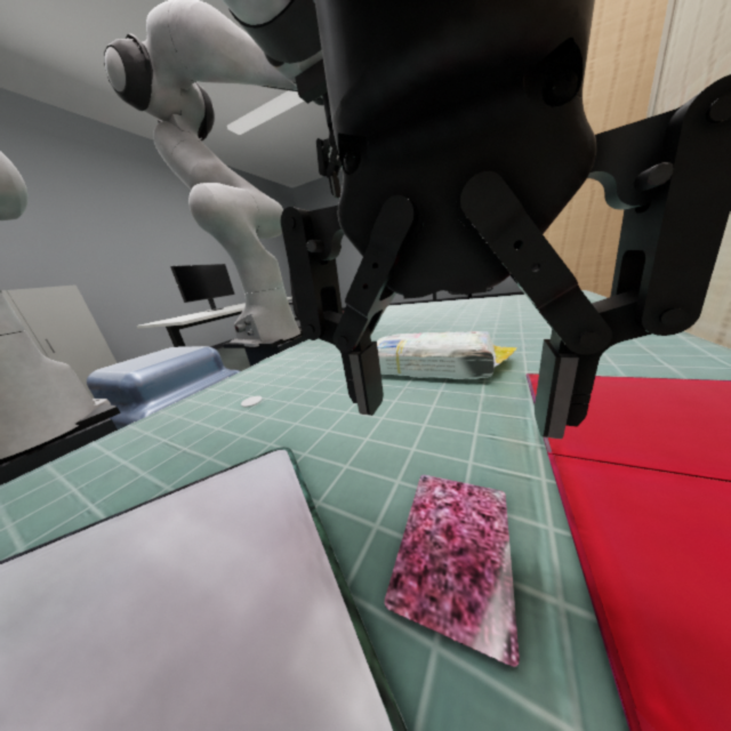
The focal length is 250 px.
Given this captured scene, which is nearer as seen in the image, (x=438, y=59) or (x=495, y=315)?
(x=438, y=59)

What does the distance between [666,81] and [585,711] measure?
3.101ft

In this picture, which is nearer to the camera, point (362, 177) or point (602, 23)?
point (362, 177)

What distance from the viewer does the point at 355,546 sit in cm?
15.2

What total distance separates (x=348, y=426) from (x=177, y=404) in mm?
307

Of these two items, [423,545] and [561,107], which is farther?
[423,545]

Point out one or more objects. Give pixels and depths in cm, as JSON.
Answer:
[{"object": "pink card", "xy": [449, 564], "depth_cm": 13.3}]

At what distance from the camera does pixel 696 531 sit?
0.130m

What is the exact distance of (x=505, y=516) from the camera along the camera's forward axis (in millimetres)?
153

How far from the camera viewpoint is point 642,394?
244 millimetres

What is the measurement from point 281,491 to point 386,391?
183mm

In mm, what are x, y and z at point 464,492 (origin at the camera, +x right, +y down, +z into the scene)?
(68, 88, 172)

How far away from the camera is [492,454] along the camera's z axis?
20.6 centimetres

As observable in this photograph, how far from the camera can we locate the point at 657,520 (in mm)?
138

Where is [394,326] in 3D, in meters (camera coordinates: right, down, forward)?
(0.082, -0.111, 0.704)

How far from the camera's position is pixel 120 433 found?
334 millimetres

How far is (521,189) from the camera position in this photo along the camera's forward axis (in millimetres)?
76

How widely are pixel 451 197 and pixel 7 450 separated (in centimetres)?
54.3
